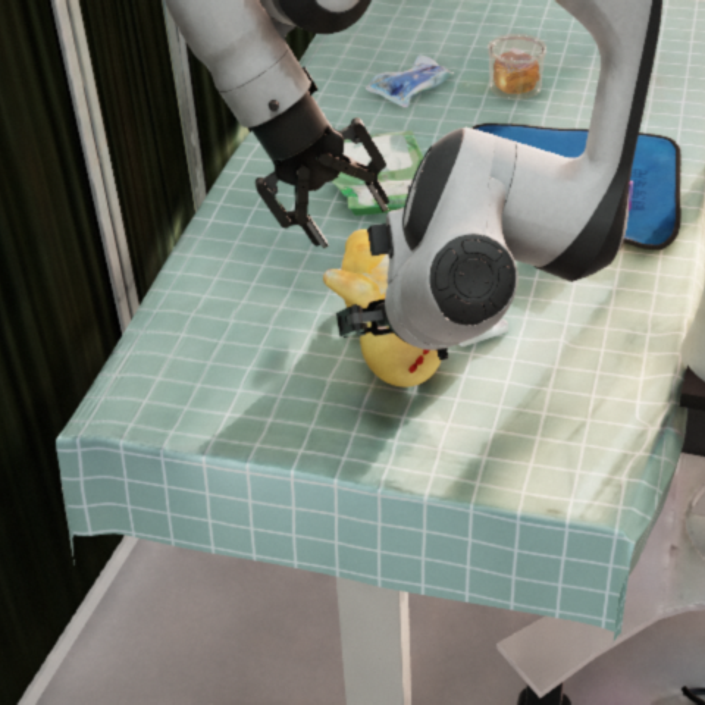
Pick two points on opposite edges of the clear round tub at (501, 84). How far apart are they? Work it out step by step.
Actual size ≈ 7.4 cm
Opposite edges: (490, 78), (541, 79)
Size in pixels = √((541 − 490)² + (79 − 78)²) = 51 px
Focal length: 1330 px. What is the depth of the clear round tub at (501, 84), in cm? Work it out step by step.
Distance = focal length × actual size ÷ size in pixels = 1330 × 7.4 ÷ 51 = 193.0 cm
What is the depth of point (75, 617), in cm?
205.2
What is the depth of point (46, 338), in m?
1.823
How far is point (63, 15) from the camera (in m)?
1.708
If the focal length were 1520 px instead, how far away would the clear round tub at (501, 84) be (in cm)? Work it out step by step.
Distance = focal length × actual size ÷ size in pixels = 1520 × 7.4 ÷ 51 = 220.5 cm
